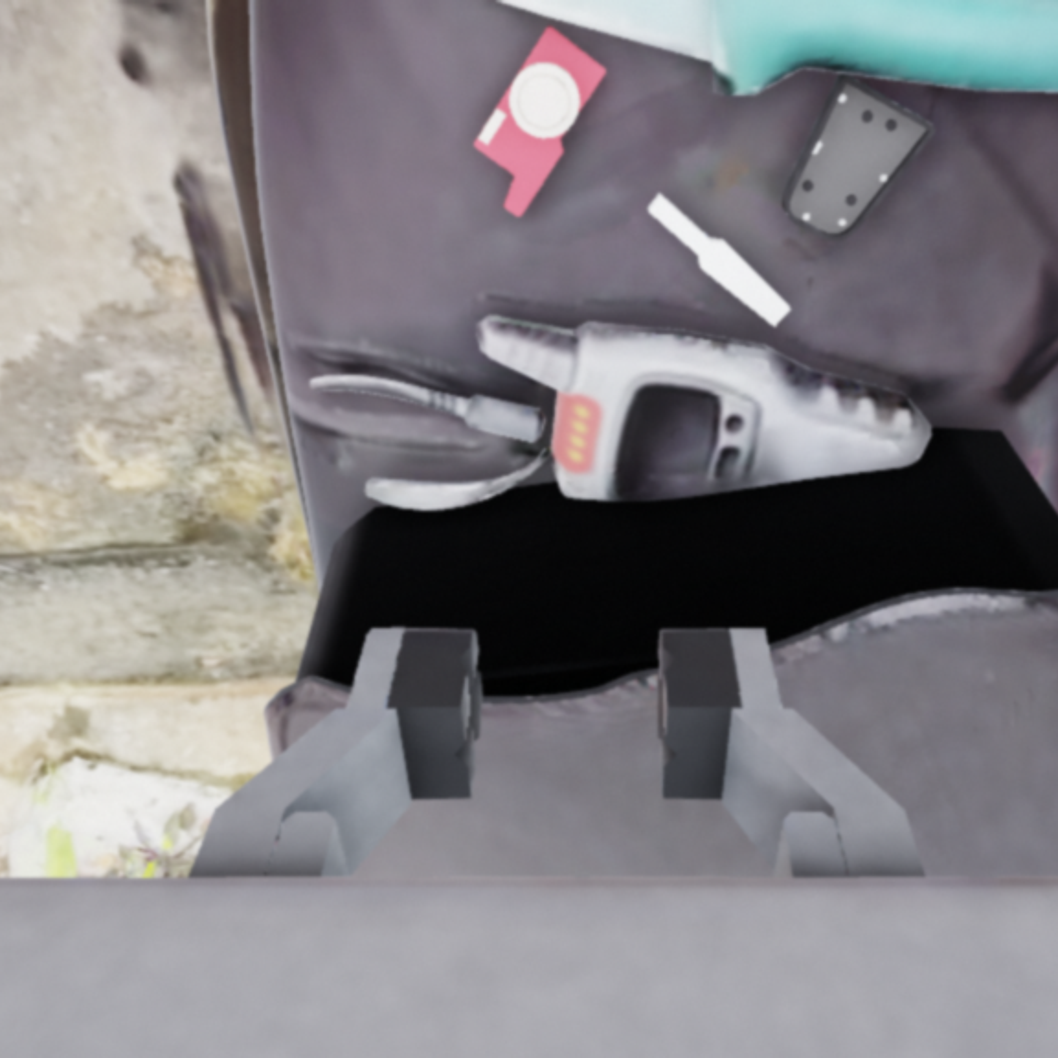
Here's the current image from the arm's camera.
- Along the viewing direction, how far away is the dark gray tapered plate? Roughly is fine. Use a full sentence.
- The picture puts the dark gray tapered plate at a depth of 0.26 m.
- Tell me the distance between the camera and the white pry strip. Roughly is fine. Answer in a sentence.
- The camera's distance to the white pry strip comes out to 0.28 m.
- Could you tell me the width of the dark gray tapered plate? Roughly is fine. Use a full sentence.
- A gripper closing on the dark gray tapered plate needs an opening of about 0.03 m.
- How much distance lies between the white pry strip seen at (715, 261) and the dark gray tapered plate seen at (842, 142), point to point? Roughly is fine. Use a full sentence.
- The 3D distance between the white pry strip seen at (715, 261) and the dark gray tapered plate seen at (842, 142) comes to 0.05 m.
